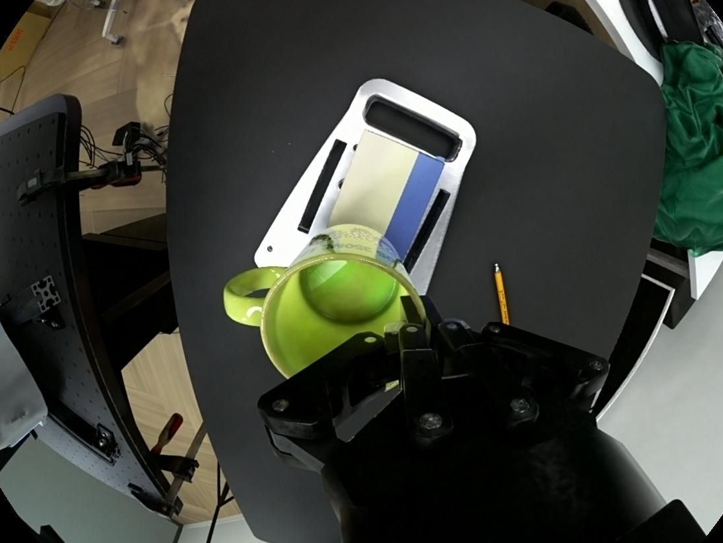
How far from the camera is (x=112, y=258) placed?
2.055ft

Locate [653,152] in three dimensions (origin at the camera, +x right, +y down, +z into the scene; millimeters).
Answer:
(435, -178, 261)

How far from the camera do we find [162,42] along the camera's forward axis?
2.611ft

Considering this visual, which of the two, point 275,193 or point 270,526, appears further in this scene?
point 270,526

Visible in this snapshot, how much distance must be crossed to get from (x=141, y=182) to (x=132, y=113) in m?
0.328

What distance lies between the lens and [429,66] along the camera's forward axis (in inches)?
9.89

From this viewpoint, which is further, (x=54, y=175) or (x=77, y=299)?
(x=77, y=299)

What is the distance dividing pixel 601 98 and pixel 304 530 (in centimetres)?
106.8

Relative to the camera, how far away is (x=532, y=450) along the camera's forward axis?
0.036 meters

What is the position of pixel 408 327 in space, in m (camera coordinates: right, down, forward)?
(0.020, 0.024, 0.125)

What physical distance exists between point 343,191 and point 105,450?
46.2 centimetres

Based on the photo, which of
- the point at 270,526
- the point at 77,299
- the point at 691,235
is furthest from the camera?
the point at 270,526

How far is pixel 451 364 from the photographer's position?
0.109m

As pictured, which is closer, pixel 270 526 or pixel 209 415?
pixel 209 415

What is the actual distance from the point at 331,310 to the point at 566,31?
0.435m

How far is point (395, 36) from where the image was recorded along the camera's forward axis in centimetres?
24.0

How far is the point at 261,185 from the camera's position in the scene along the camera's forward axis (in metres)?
0.294

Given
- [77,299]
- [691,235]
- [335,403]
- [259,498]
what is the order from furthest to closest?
[259,498], [691,235], [77,299], [335,403]

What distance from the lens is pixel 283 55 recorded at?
0.811 ft

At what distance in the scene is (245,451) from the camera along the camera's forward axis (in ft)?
1.441

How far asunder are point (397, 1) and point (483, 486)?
37.5cm

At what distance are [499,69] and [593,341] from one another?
1.376 feet

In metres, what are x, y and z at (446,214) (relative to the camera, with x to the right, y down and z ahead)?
(0.084, -0.056, 0.283)
